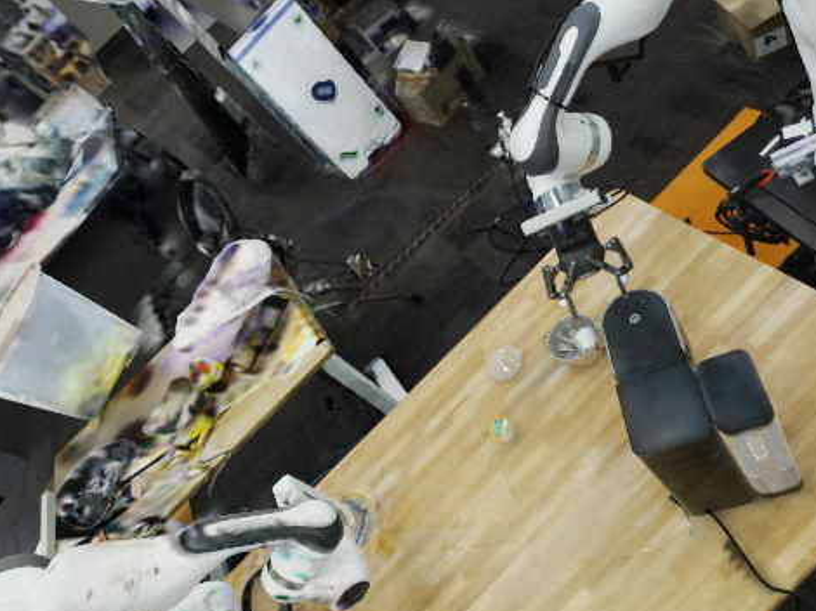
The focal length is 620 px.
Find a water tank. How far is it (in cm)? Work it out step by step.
Location: (763, 462)
Edges: (740, 466), (789, 446)
Apparent span = √((789 − 740)² + (466 − 446)²) = 53 px
Physical span ≈ 7.8 cm
Distance = focal length × physical span ÷ apparent span = 620 × 7.8 ÷ 53 = 91.2 cm
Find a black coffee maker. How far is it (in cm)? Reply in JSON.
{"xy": [709, 464], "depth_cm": 93.7}
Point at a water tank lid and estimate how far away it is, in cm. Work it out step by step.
Location: (745, 391)
Edges: (721, 354), (748, 430)
Apparent span = √((748 − 721)² + (430 − 354)²) = 81 px
Physical span ≈ 12.0 cm
Distance = focal length × physical span ÷ apparent span = 620 × 12.0 ÷ 81 = 91.9 cm
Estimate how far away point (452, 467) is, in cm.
144.4
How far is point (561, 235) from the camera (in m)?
1.05
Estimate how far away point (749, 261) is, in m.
1.33
